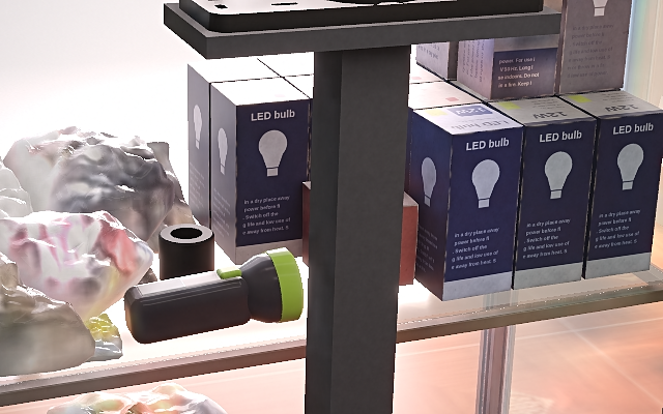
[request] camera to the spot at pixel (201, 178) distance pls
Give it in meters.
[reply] The camera is separated from the spot at pixel (201, 178) by 1.44 metres.
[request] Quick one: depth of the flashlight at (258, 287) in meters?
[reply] Along the camera's viewing axis, the flashlight at (258, 287) is 1.21 metres out.
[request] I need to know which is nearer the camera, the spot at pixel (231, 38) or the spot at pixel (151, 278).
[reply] Between the spot at pixel (151, 278) and the spot at pixel (231, 38), the nearer to the camera turns out to be the spot at pixel (231, 38).
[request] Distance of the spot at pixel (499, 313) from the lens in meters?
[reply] The range from the camera to the spot at pixel (499, 313) is 1.29 metres.
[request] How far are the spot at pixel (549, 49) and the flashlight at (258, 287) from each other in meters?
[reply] The distance of the spot at pixel (549, 49) from the flashlight at (258, 287) is about 0.37 metres.
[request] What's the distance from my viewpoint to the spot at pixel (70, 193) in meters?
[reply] Looking through the camera, the spot at pixel (70, 193) is about 1.32 metres away.
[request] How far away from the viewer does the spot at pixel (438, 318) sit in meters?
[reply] The spot at pixel (438, 318) sits 1.28 metres from the camera.
